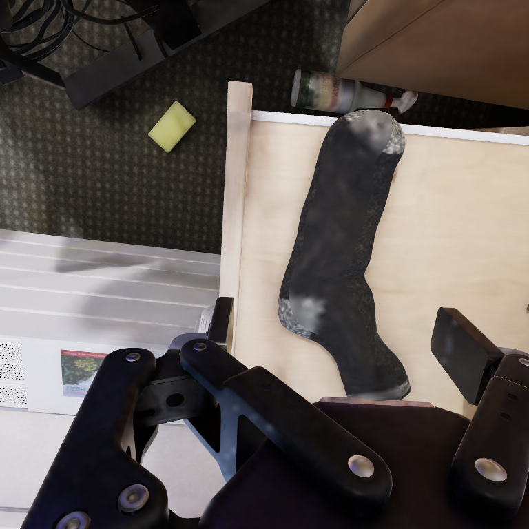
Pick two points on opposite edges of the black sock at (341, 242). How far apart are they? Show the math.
True size ≈ 27.3 cm
Endpoints: (339, 117), (345, 391)
Size in pixels = √((345 - 339)² + (391 - 117)²) = 274 px
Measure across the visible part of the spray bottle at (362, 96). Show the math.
True size ≈ 31.1 cm
Endpoints: (292, 87), (413, 104)
Size in pixels = √((413 - 292)² + (104 - 87)²) = 122 px
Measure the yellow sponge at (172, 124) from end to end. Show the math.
True size ≈ 11.5 cm
Endpoints: (157, 143), (186, 110)
Size in pixels = √((186 - 157)² + (143 - 110)²) = 44 px
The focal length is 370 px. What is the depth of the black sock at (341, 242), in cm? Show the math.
Distance from the camera = focal length × true size / size in pixels = 370 × 27.3 / 274 = 36.9 cm
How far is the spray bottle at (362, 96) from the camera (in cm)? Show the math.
Distance from the camera = focal length × true size / size in pixels = 370 × 31.1 / 122 = 94.3 cm
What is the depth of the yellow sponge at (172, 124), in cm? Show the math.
Distance from the camera = focal length × true size / size in pixels = 370 × 11.5 / 44 = 96.7 cm
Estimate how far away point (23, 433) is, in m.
0.495
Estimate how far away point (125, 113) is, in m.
0.962
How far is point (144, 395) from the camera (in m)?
0.103
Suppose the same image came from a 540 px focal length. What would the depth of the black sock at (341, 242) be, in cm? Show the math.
Distance from the camera = focal length × true size / size in pixels = 540 × 27.3 / 274 = 53.8 cm
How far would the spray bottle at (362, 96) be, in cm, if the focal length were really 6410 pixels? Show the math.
Distance from the camera = focal length × true size / size in pixels = 6410 × 31.1 / 122 = 1634.0 cm
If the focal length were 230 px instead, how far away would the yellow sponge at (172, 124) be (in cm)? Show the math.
Distance from the camera = focal length × true size / size in pixels = 230 × 11.5 / 44 = 60.1 cm
